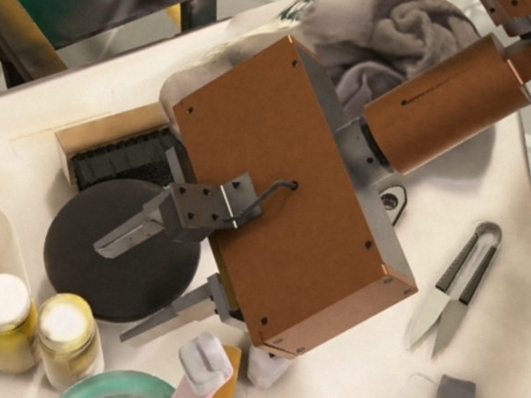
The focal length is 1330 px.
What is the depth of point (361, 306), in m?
0.695
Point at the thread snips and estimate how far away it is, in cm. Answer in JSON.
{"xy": [455, 306], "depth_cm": 86.7}
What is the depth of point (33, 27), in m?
1.221
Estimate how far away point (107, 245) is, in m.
0.770
